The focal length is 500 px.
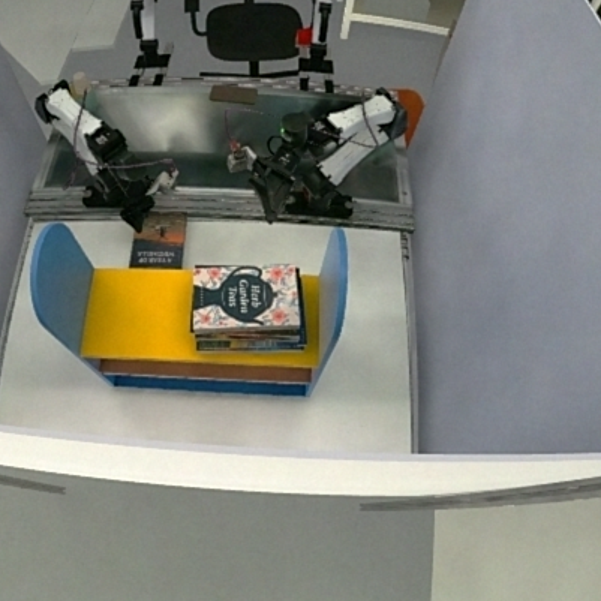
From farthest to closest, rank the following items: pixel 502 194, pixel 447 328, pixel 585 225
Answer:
pixel 447 328, pixel 502 194, pixel 585 225

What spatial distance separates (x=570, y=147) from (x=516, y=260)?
0.238 metres

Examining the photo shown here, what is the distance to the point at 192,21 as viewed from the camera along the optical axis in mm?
2143

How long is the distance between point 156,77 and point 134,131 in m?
0.270

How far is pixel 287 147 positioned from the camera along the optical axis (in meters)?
1.081

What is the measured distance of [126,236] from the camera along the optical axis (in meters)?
1.370

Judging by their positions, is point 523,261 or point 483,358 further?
point 483,358

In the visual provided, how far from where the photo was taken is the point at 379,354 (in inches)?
51.18

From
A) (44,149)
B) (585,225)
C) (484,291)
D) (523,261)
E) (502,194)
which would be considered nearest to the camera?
(585,225)

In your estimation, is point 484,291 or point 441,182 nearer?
point 484,291

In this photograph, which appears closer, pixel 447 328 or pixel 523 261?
pixel 523 261

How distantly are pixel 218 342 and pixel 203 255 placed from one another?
1.588 ft

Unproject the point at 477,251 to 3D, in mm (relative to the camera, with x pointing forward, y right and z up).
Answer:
(1010, 375, 110)

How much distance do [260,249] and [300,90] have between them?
66.9cm

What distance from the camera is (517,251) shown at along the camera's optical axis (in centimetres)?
83.0

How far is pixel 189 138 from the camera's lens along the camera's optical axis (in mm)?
1528

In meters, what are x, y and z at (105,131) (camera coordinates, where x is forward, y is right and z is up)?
(1.104, -0.463, 0.424)

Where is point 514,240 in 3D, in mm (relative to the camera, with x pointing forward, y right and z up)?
(843, 388, 114)

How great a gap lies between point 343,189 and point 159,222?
1.834 ft

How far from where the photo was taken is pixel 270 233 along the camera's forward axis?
141.3cm

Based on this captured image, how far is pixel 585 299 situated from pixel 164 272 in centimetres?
80.3

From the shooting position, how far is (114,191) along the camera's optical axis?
134.0cm

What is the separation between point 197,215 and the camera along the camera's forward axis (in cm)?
144.2
